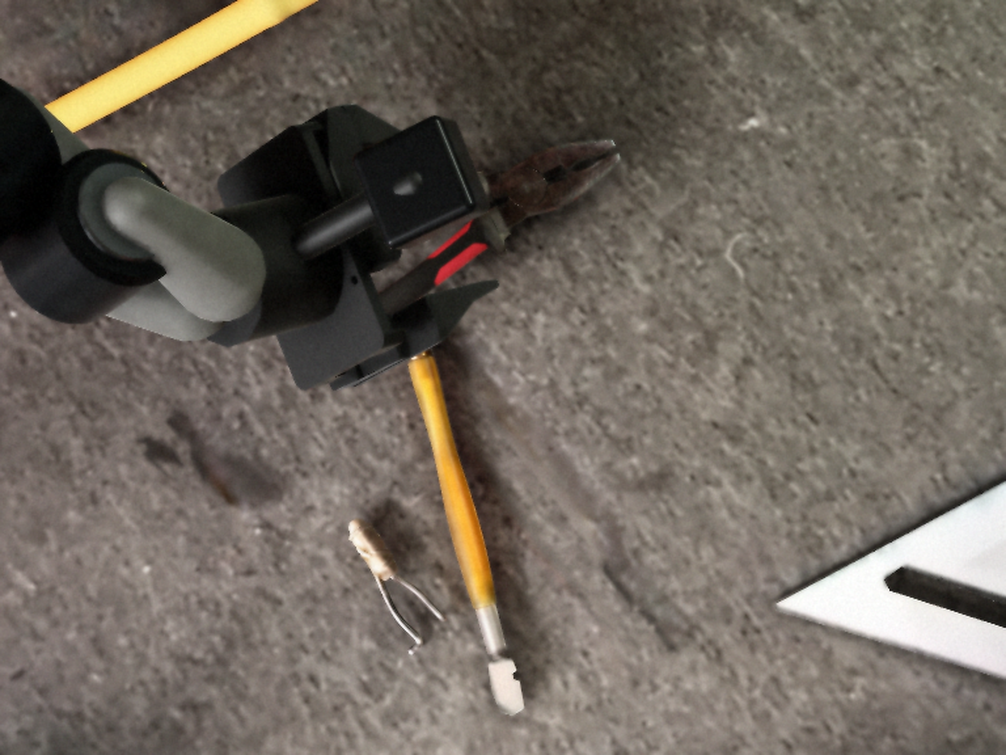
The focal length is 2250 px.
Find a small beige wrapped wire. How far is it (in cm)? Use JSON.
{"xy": [385, 562], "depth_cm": 102.9}
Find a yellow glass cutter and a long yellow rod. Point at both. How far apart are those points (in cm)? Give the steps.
Yellow glass cutter: at (466, 540), depth ~ 102.6 cm
Long yellow rod: at (224, 22), depth ~ 104.5 cm
Gap in the image plane ~ 26.4 cm
Depth gap = 104.5 - 102.6 = 1.9 cm
Straight-line distance = sqrt(gap in the image plane**2 + depth gap**2) = sqrt(26.4**2 + 1.9**2) = 26.5 cm
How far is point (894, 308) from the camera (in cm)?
104.2
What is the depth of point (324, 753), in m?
1.036
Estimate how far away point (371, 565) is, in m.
1.032
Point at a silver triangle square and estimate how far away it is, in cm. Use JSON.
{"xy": [971, 548], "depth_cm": 102.3}
